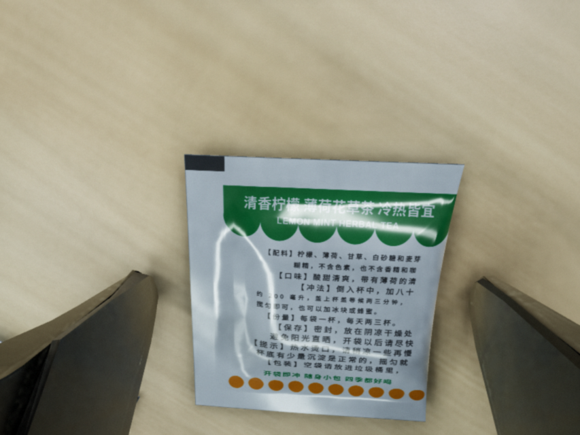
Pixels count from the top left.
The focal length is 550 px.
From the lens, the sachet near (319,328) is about 14.8 cm away.
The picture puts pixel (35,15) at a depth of 13.0 cm.
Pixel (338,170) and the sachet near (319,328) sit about 4.4 cm from each other.
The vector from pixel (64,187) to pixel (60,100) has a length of 2.4 cm.
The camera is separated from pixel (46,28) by 13.1 cm.
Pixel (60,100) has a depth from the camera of 13.7 cm.
